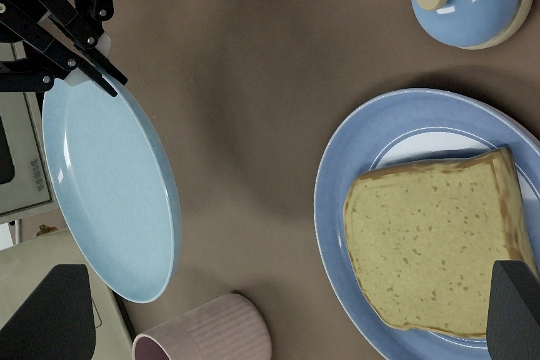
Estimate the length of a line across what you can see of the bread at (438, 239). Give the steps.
Real span ≈ 11.2 cm
Edge pixels: (420, 160), (461, 337)
Apparent span = √((461 - 420)² + (337 - 160)²) = 182 px
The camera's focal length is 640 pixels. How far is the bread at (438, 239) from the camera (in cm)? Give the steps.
Depth = focal length × real span / apparent span = 640 × 11.2 / 182 = 39.4 cm
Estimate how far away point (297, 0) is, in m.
0.458
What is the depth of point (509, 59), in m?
0.356
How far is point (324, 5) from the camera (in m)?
0.441
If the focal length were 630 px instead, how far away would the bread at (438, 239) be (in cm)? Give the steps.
Depth = focal length × real span / apparent span = 630 × 11.2 / 182 = 38.8 cm
